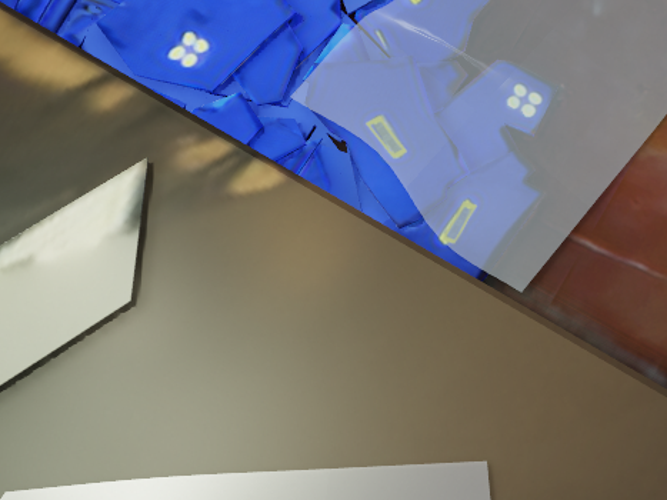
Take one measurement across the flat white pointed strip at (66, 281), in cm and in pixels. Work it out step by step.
True size ~ 2.8 cm
Endpoints: (31, 227), (94, 324)
Size in pixels = sqrt((94 - 31)**2 + (324 - 227)**2) = 116 px
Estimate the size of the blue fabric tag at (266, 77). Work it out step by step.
True size ~ 3.1 cm
Endpoints: (248, 96), (301, 43)
Size in pixels = sqrt((301 - 248)**2 + (96 - 43)**2) = 75 px
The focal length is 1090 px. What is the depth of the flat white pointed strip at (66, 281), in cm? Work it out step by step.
Distance from the camera = focal length * true size / size in pixels = 1090 * 2.8 / 116 = 26.3 cm
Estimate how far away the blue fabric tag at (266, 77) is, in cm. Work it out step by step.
Distance from the camera = focal length * true size / size in pixels = 1090 * 3.1 / 75 = 45.1 cm
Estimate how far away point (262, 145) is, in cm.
44.4
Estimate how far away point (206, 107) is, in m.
0.451
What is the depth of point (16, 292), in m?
0.250
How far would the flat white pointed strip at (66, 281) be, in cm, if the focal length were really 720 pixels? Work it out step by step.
Distance from the camera = focal length * true size / size in pixels = 720 * 2.8 / 116 = 17.4 cm
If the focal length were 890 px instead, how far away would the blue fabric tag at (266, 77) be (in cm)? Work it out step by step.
Distance from the camera = focal length * true size / size in pixels = 890 * 3.1 / 75 = 36.8 cm
